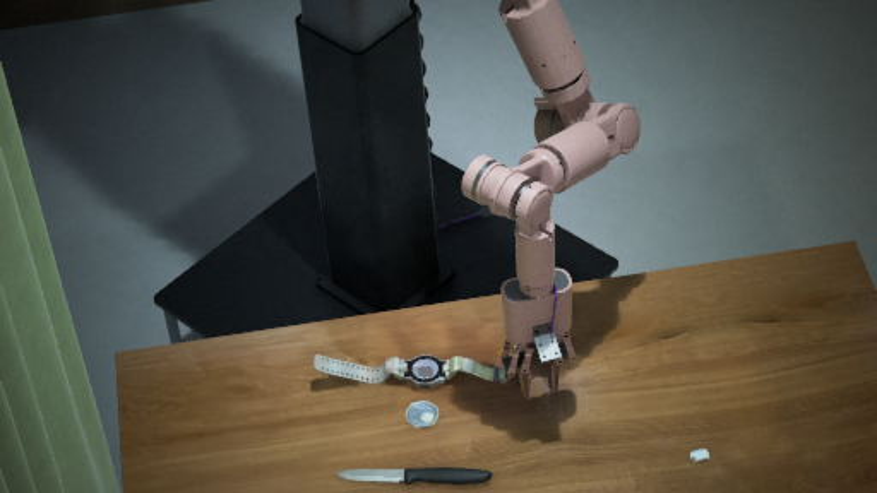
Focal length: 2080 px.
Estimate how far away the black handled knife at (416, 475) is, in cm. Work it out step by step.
Actual size ≈ 19.5 cm
Endpoints: (341, 475), (491, 475)
Size in the image = 491 - 341 = 150 px
Distance = focal length × actual size / size in the image = 2080 × 19.5 / 150 = 270.4 cm
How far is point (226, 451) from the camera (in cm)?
274.0
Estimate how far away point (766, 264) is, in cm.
291.9
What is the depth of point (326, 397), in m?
2.794
